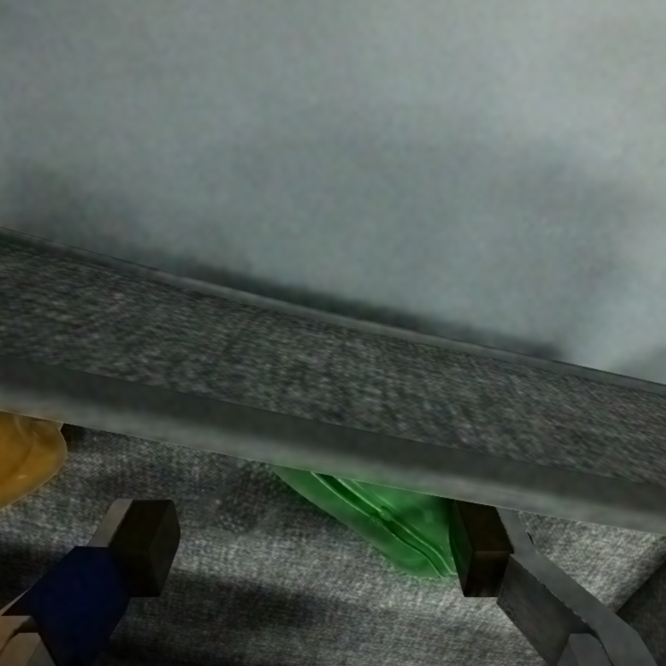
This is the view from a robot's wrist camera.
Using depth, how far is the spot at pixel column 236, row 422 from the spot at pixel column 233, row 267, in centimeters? 15.0cm.
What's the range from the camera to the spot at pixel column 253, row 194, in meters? 0.185m.
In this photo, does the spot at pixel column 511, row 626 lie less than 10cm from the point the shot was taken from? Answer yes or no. No.
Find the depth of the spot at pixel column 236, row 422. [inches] 2.4in.
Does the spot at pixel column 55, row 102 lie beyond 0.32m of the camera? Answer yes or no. No.
